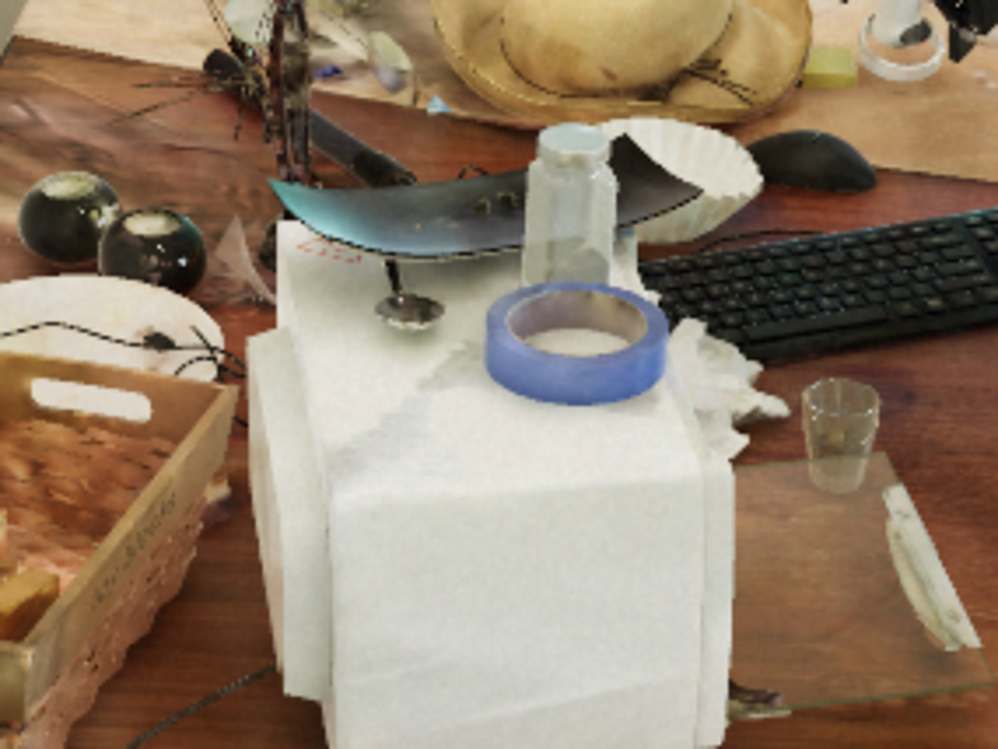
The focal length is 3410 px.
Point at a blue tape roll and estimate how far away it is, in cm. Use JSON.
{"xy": [520, 369], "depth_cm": 194.7}
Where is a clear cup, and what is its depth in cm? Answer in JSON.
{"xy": [831, 400], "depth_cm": 227.3}
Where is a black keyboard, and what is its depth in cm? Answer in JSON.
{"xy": [817, 299], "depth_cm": 247.5}
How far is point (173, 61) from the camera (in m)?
2.86
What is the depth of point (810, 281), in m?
2.49
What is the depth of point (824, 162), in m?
2.67
